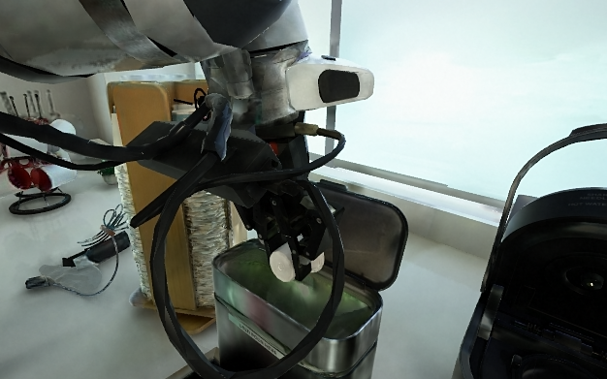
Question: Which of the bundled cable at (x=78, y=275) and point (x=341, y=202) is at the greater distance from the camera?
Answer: The bundled cable at (x=78, y=275).

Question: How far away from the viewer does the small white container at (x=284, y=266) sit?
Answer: 34.2 cm.

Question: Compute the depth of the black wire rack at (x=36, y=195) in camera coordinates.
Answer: 112.5 cm.

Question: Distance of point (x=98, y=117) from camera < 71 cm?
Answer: No.

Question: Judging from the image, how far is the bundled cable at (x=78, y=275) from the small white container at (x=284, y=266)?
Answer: 68.7 cm.

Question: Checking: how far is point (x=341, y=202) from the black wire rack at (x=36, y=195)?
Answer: 124.6 cm.

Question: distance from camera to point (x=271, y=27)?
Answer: 21.0 cm.

